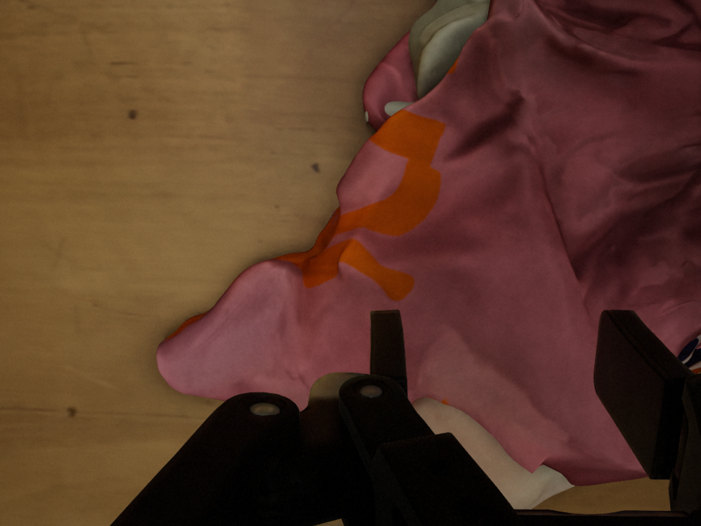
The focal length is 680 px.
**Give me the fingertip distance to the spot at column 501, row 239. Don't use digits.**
ninety-eight millimetres

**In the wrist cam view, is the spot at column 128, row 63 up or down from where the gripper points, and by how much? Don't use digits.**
sixty-five millimetres up

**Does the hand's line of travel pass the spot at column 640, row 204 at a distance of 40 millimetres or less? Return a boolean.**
false

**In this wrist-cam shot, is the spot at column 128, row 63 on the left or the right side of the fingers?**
left

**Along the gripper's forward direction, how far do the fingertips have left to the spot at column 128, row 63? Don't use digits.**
one hundred seventy-five millimetres

